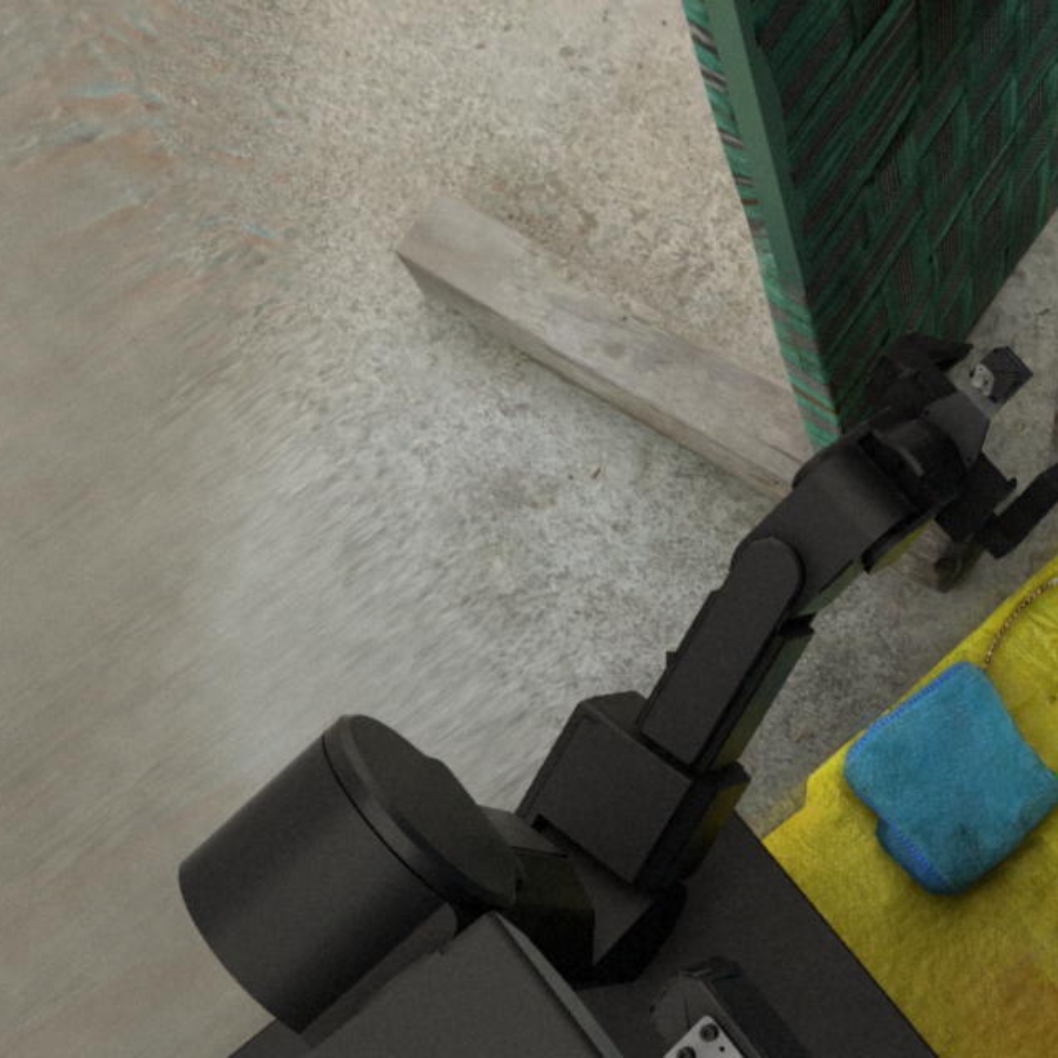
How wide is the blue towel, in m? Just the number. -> 0.14
